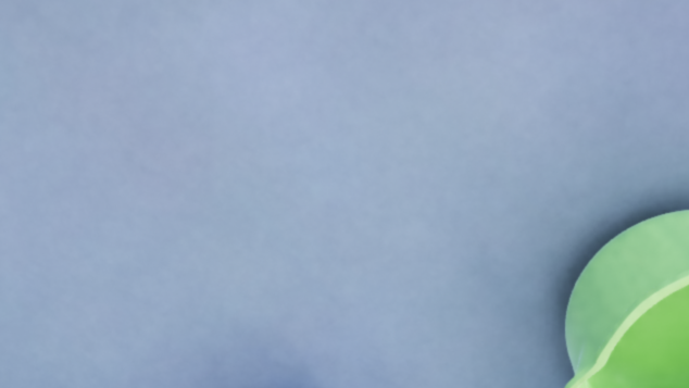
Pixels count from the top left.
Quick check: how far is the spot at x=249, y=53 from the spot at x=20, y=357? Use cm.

13 centimeters

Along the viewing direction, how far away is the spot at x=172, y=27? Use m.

0.24 meters

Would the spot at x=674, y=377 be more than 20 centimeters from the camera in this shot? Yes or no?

yes

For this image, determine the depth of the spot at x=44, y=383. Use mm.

292 millimeters

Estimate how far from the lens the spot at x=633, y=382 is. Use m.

0.29 meters

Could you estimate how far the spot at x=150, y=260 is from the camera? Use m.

0.27 meters

